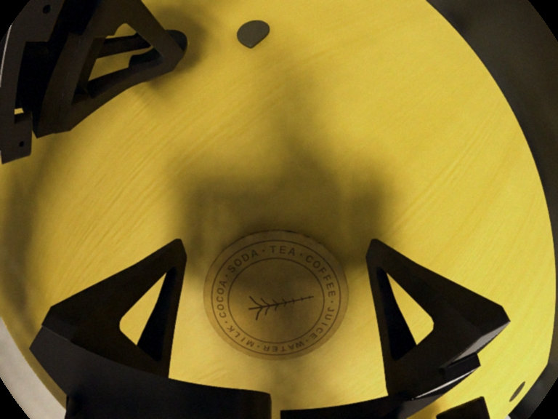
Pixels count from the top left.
Operator: What distance is the round coaster at (289, 295) from the camera at in centimeters? Roughly is fine. Leave out the unit.
Robot: 14
Operator: distance camera point (506, 224)
Give it in centimeters. Roughly is fine. Leave out the unit.
Robot: 15
Operator: How far into the scene is point (172, 161), counting from the camera in centimeters? Roughly is fine. Leave out the unit.
Robot: 14
Operator: Camera distance of point (155, 300) in centimeters? Roughly is fine. Leave out the unit.
Robot: 14
Operator: the depth at point (280, 378) in centimeters? Roughly is fine. Leave out the unit.
Robot: 14
Operator: Give me the depth of point (265, 363). Give it in centimeters. Roughly is fine. Leave out the unit.
Robot: 14
